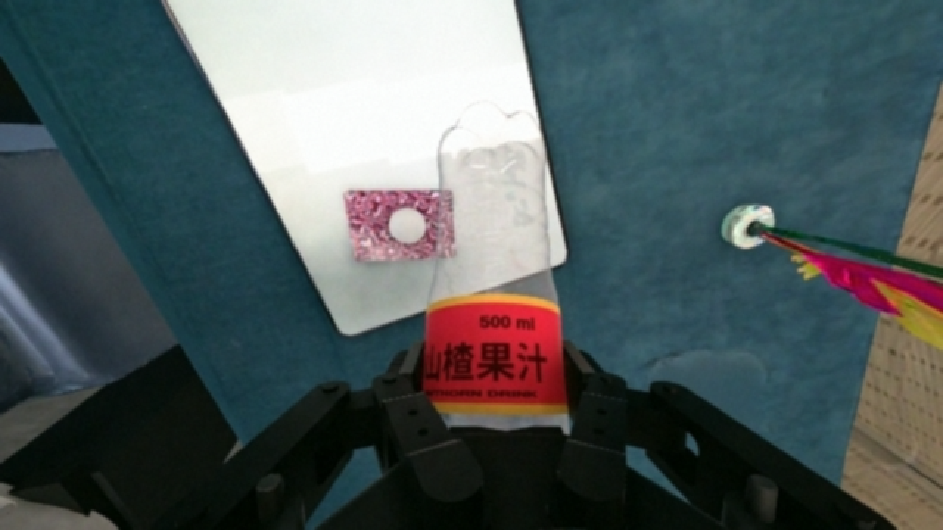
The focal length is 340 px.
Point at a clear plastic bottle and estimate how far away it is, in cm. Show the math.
Pixel: (503, 174)
Opposite edges: (433, 275), (550, 265)
Span in pixels = √((550 − 433)² + (275 − 265)²) = 117 px
True span ≈ 5.4 cm
Distance from the camera = focal length × true span ÷ span in pixels = 340 × 5.4 ÷ 117 = 15.7 cm
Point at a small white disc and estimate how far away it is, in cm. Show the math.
Pixel: (414, 228)
Opposite edges: (388, 225), (425, 225)
Span in pixels = 425 − 388 = 37 px
True span ≈ 2.9 cm
Distance from the camera = focal length × true span ÷ span in pixels = 340 × 2.9 ÷ 37 = 26.6 cm
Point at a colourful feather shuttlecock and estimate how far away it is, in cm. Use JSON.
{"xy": [912, 301], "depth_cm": 21.4}
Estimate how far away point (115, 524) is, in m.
0.356
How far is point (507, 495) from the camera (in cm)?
6.9
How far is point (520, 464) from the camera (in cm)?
7.8
